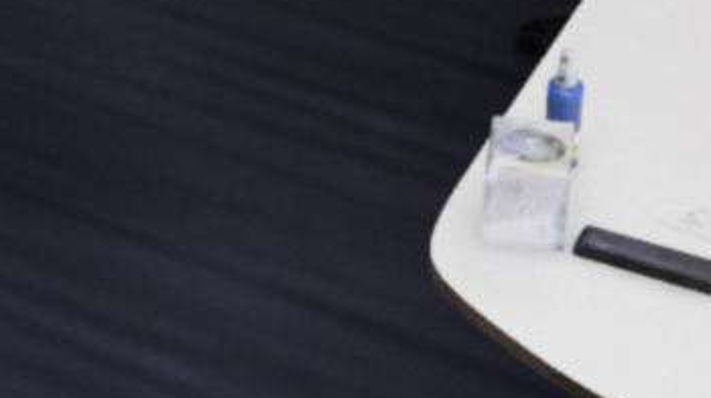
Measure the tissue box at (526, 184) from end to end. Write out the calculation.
True span ≈ 17.0 cm
Edges: (521, 247), (533, 120)
Span in the image = sqrt((533 - 521)^2 + (247 - 120)^2) = 128 px
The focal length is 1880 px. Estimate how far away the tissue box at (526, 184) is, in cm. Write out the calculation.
Distance = focal length * true span / span in the image = 1880 * 17.0 / 128 = 249.7 cm
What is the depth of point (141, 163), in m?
3.81
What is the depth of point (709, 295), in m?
2.44
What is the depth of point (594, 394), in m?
2.32
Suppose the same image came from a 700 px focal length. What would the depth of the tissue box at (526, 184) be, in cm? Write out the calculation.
Distance = focal length * true span / span in the image = 700 * 17.0 / 128 = 93.0 cm
